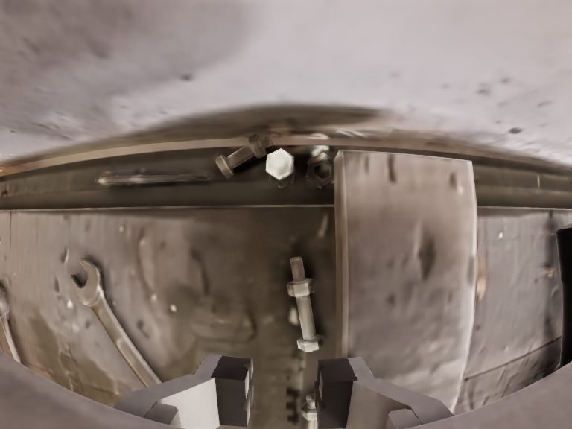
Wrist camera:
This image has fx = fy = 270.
(1) What's the actual width across the upright bolt at column 277, row 168 in centimetres?
Solution: 1.4 cm
(2) Work out whether the thin metal rod or the small wrench at column 94, row 290 is the more distant one.
Solution: the thin metal rod
(3) Tell me which of the small dark bolt at column 258, row 150 and the silver bolt at column 299, row 288 sits nearer to the lens.
Solution: the silver bolt
